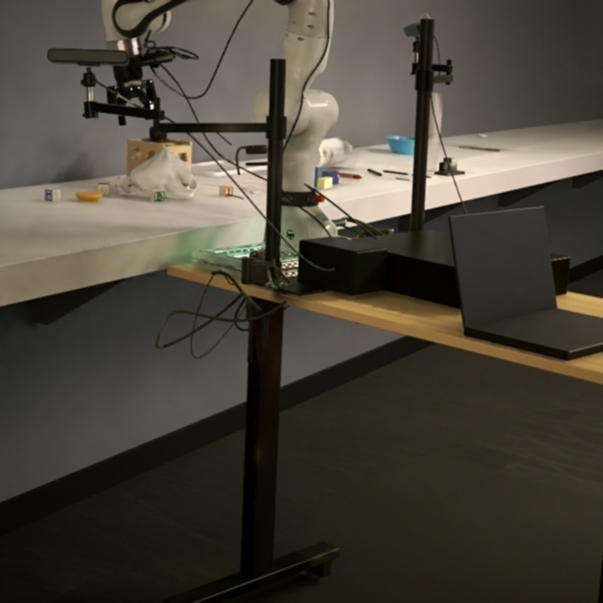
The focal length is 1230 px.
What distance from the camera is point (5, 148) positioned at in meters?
3.540

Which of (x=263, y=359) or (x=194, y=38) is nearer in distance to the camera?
(x=263, y=359)

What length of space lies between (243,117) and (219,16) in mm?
402

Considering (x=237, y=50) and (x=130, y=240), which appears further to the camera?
(x=237, y=50)

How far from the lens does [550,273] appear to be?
2613mm

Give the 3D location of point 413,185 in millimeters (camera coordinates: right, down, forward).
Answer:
(284, -294, 3132)

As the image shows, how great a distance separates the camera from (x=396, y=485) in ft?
14.299

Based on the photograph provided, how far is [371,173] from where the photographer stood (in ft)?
14.570

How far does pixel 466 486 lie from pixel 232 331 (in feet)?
3.487

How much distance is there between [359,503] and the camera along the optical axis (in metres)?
4.175

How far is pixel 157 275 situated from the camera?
425.7 cm

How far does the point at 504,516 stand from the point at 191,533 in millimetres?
1060

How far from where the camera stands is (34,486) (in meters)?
3.883

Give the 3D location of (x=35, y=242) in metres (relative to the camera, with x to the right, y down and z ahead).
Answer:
(-0.600, -0.134, 2.788)

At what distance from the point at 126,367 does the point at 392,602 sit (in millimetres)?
1276

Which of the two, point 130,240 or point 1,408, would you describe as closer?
point 130,240

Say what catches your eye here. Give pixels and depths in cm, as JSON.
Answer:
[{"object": "laptop", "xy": [509, 261], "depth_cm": 251.6}, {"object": "white bag", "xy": [150, 175], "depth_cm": 351.1}]

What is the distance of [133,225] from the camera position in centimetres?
307.5
